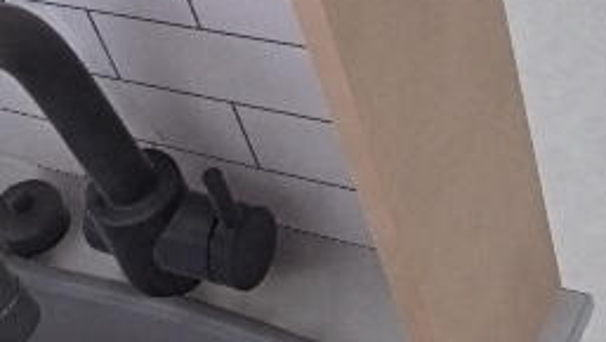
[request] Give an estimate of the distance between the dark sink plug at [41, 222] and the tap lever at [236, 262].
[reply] 107 millimetres
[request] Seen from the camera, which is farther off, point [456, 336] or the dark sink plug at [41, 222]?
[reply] the dark sink plug at [41, 222]
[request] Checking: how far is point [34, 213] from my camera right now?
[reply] 594 millimetres
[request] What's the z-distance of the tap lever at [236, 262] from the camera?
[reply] 525 millimetres
